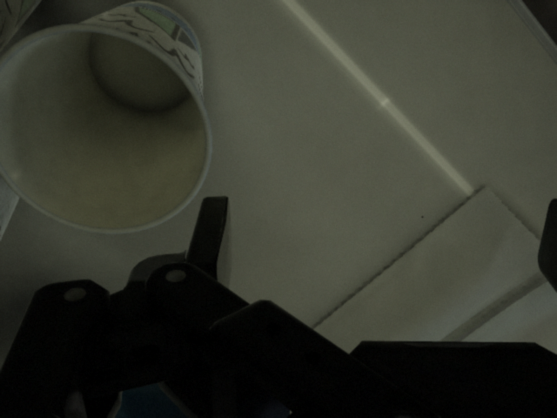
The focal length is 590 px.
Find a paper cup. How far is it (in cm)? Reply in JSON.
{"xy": [140, 148], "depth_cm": 30.5}
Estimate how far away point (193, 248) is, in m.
0.131
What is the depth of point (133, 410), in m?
0.469
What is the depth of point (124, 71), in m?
0.325
